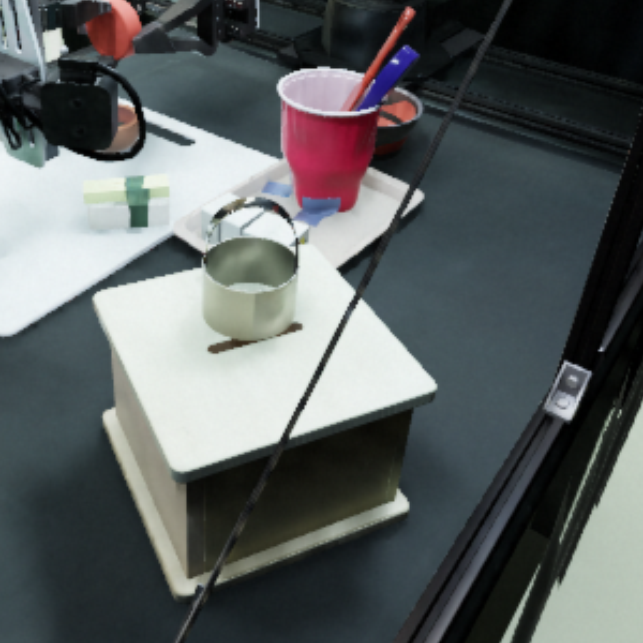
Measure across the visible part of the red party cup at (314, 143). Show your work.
True size ≈ 8.5 cm
Endpoints: (281, 135), (370, 158)
Apparent size = √((370 - 281)² + (158 - 135)²) = 92 px
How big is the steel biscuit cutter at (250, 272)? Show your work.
True size ≈ 8.1 cm
Endpoints: (250, 197), (250, 340)
Apparent size = 340 - 197 = 143 px
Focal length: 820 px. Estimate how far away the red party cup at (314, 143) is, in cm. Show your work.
Distance = focal length × true size / apparent size = 820 × 8.5 / 92 = 75.8 cm
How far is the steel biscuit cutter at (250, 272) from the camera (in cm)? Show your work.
Distance = focal length × true size / apparent size = 820 × 8.1 / 143 = 46.4 cm
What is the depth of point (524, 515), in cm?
50.8
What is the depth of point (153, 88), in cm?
100.4
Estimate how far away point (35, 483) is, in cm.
50.6
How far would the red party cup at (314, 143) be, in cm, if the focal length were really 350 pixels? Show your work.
Distance = focal length × true size / apparent size = 350 × 8.5 / 92 = 32.3 cm
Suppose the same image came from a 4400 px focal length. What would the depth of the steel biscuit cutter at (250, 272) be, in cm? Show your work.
Distance = focal length × true size / apparent size = 4400 × 8.1 / 143 = 249.2 cm
